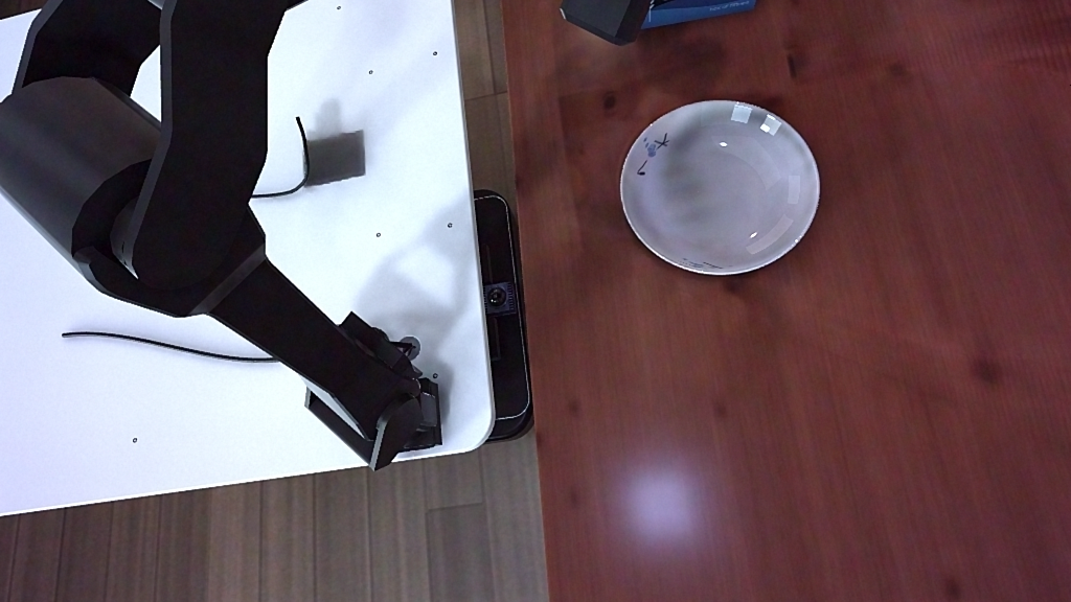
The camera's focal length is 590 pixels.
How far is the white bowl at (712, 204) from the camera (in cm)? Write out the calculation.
Physical size ≈ 17.8 cm
Edges: (620, 187), (819, 187)
Apparent size = 819 − 620 = 199 px
Distance = focal length × physical size / apparent size = 590 × 17.8 / 199 = 52.8 cm
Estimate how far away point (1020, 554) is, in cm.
45.9
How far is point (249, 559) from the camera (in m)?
1.326
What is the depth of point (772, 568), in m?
0.487
